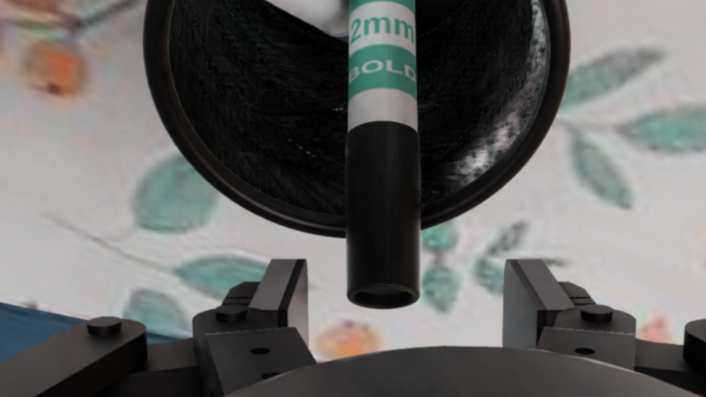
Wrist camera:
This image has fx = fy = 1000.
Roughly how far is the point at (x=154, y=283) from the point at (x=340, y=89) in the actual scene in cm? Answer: about 12.7 cm
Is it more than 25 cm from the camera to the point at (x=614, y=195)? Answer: yep
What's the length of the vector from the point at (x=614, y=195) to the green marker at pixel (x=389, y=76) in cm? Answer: about 14.5 cm
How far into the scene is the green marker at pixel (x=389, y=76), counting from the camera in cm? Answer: about 23.1 cm
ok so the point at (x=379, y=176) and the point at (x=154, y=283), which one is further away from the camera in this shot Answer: the point at (x=154, y=283)
